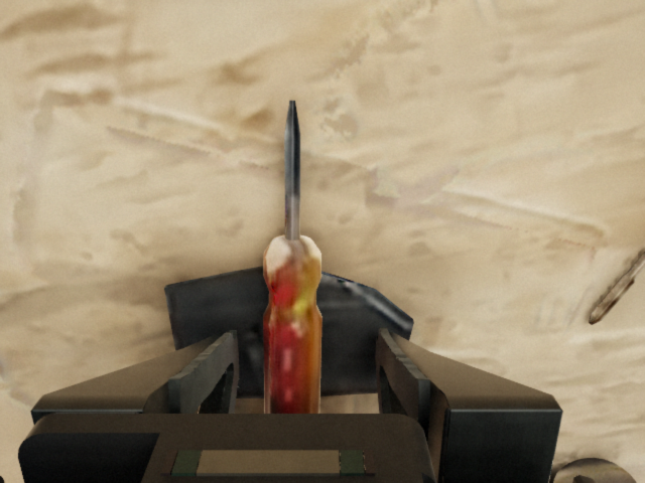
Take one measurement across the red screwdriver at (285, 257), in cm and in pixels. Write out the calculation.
Real size ~ 1.7 cm
Opposite edges: (264, 257), (321, 257)
Apparent size = 321 - 264 = 57 px
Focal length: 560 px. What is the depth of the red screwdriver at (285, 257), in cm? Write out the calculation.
Distance from the camera = focal length * real size / apparent size = 560 * 1.7 / 57 = 16.7 cm
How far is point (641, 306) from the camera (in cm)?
18.9
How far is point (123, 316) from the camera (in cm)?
18.3
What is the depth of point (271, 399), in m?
0.176
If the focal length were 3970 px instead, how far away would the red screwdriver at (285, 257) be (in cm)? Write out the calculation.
Distance from the camera = focal length * real size / apparent size = 3970 * 1.7 / 57 = 118.4 cm
